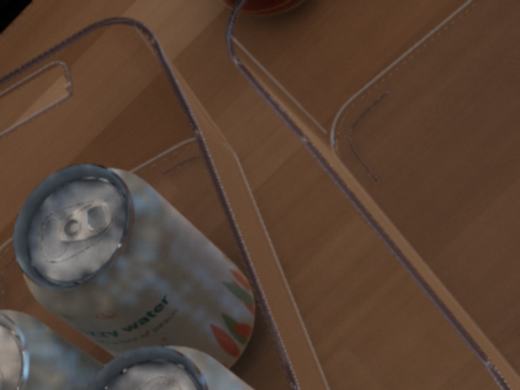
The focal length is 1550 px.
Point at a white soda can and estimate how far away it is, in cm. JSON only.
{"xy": [93, 264], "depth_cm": 60.9}
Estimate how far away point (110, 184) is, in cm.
62.3
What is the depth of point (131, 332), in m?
0.64
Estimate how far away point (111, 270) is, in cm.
60.6
